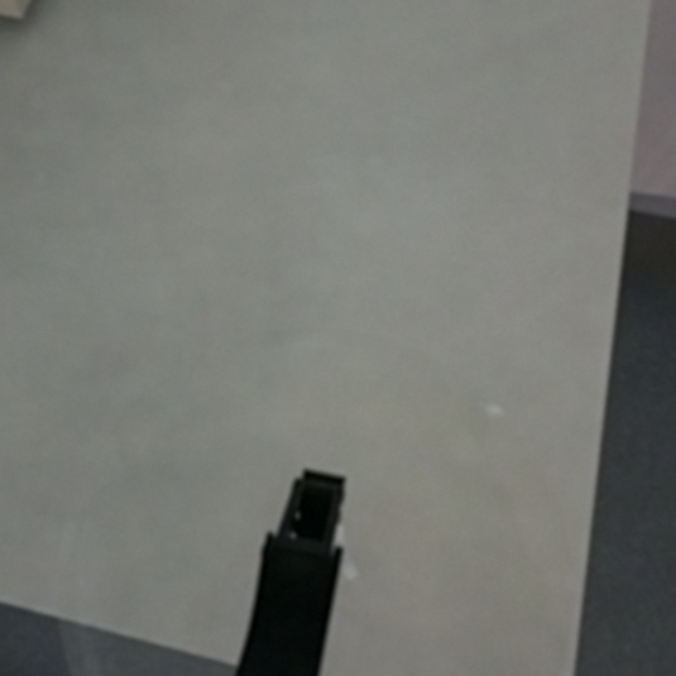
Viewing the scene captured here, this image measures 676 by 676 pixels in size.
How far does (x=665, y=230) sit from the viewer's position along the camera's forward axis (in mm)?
1176

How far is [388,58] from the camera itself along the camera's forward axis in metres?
0.502

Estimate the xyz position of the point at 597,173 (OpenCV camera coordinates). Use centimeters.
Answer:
(14.5, -9.2, 47.2)

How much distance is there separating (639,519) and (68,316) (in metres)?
0.958

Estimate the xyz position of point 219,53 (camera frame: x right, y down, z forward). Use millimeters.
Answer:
(-75, -175, 501)

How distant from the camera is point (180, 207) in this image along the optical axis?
0.455 metres

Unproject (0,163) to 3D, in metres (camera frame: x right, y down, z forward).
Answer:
(-0.199, -0.103, 0.464)

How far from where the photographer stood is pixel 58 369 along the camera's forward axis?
412mm

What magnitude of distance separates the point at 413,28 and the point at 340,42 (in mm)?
47

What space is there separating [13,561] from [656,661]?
0.962 meters

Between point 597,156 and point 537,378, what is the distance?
0.144 meters

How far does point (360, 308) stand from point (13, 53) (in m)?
0.278

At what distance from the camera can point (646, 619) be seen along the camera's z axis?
109.4 centimetres

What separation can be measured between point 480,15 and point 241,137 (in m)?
0.171

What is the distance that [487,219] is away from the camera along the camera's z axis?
458 millimetres

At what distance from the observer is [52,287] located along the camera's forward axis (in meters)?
0.432

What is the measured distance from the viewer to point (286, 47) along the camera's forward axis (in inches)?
19.85

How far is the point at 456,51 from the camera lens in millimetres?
506
